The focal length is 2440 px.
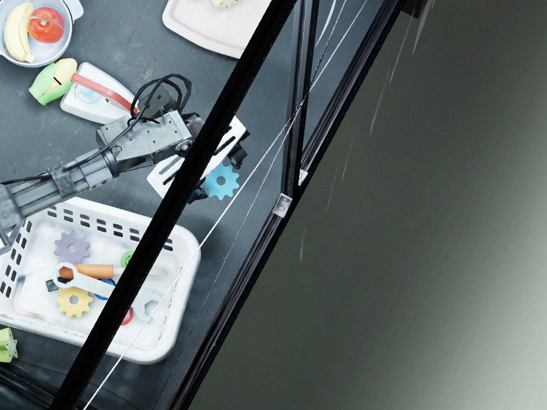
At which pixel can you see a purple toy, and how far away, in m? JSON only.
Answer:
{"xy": [68, 258], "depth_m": 3.543}

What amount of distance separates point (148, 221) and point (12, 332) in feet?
0.895

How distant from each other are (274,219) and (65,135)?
1.089 feet

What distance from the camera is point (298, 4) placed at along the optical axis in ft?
8.311

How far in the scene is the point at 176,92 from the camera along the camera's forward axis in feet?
11.841

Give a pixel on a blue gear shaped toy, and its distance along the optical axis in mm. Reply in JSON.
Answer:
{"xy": [227, 175], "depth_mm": 3457}

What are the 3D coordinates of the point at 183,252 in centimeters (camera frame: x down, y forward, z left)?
(6.8, 349.5, 12.9)

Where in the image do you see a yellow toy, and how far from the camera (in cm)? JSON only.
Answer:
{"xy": [77, 310], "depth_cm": 352.8}

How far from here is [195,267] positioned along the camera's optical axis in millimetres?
3447

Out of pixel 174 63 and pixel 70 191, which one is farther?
pixel 174 63

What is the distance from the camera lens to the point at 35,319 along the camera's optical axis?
135.30 inches

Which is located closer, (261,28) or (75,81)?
(261,28)

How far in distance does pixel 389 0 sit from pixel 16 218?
0.755 m

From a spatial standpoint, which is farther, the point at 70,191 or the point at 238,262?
the point at 238,262

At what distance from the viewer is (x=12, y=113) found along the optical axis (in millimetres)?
3600

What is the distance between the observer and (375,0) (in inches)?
143.30

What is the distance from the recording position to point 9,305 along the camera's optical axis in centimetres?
352.4

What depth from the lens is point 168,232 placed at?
226.0cm

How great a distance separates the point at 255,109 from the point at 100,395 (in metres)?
0.478

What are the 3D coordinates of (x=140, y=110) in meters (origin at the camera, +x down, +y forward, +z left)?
(-0.131, 3.373, 0.183)

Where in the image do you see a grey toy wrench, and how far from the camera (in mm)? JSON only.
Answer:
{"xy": [94, 285], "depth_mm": 3517}
